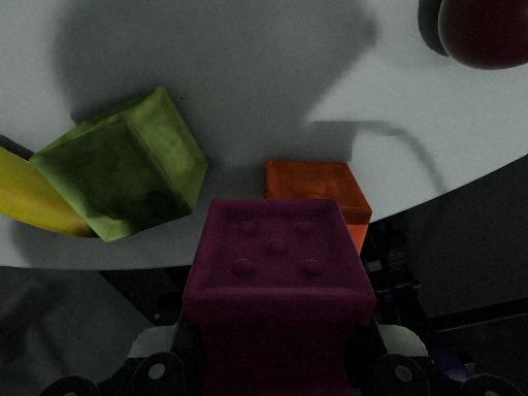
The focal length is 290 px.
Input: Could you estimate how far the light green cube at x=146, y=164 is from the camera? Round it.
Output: 13 cm.
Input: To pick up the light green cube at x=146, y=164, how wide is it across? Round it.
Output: 7 cm.
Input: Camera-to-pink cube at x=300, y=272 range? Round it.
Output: 9 cm.
